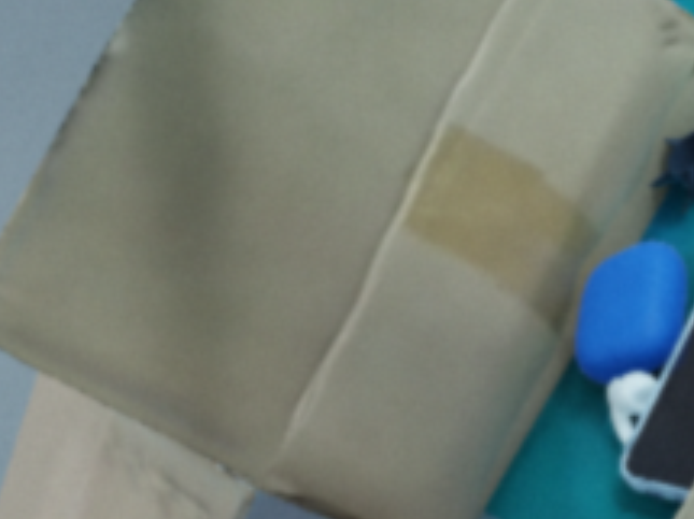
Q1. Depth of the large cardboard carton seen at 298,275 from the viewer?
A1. 0.468 m

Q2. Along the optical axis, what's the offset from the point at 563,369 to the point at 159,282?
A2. -0.094 m

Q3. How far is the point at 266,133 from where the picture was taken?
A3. 0.460 m

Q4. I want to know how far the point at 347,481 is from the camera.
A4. 0.486 m

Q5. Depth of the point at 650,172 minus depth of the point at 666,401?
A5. 0.092 m

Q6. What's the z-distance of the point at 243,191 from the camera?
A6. 0.457 m

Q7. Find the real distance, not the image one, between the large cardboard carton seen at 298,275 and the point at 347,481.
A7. 0.091 m

